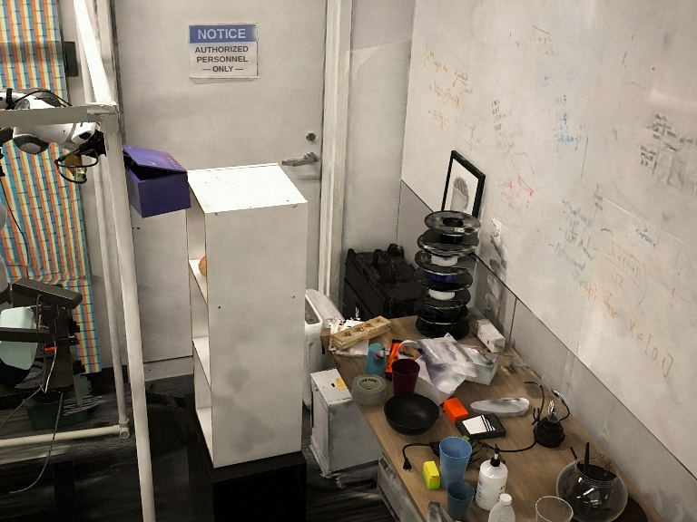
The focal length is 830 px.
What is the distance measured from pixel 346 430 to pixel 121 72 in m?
1.69

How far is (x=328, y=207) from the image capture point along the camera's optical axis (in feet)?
12.49

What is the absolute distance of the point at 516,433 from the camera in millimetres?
2555

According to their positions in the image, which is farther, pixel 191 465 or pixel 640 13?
pixel 191 465

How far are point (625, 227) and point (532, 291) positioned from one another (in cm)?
57.4

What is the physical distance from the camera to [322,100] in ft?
12.01

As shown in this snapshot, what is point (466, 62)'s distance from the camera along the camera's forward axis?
10.090ft

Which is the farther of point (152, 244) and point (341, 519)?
point (152, 244)

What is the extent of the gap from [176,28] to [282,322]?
1457mm

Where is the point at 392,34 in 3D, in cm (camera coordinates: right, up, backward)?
(18.5, 95.0, -348.9)

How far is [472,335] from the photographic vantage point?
3.03m

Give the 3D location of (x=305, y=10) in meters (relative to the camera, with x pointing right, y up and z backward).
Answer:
(-0.179, 1.041, -3.451)

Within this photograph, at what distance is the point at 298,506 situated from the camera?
280.7 centimetres

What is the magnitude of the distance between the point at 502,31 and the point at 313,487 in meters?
1.87

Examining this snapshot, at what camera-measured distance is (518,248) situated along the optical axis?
9.390ft

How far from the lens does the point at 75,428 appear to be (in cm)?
356.7

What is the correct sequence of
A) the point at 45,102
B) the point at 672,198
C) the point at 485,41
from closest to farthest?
the point at 672,198
the point at 45,102
the point at 485,41
